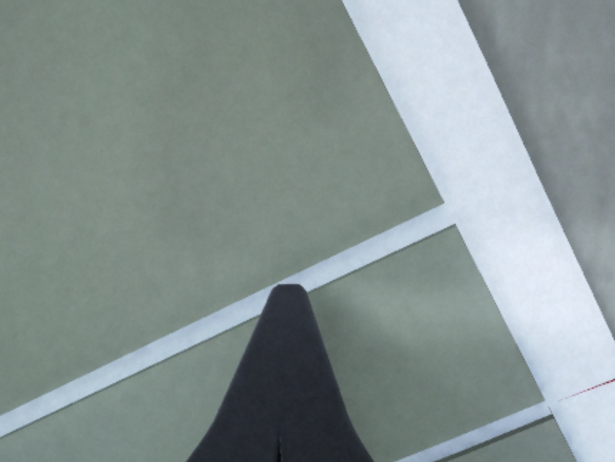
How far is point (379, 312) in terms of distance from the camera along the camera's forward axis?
129 mm

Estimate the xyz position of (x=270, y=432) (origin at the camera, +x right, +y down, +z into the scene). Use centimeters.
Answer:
(-0.4, 2.1, 7.3)

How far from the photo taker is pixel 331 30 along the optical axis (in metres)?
0.113

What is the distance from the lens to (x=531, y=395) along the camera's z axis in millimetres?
132

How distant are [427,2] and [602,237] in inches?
2.11

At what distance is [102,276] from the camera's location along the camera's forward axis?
5.26 inches

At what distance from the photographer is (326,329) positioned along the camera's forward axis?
5.19 inches

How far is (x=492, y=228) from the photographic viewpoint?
12.4 cm

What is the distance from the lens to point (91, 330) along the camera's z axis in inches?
5.41

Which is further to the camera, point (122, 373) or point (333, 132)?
point (122, 373)

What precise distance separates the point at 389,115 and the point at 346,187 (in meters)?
0.015

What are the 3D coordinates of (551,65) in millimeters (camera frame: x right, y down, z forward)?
(42, -28, 116)

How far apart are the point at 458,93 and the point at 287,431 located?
68 millimetres

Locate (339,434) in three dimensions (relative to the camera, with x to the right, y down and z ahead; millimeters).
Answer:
(3, 22, 72)

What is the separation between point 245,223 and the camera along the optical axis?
127 millimetres

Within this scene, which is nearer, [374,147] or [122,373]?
[374,147]

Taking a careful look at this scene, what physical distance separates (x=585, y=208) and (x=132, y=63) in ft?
0.281

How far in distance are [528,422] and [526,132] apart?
2.29 inches

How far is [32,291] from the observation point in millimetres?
136

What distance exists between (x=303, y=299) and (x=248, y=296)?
3.6cm
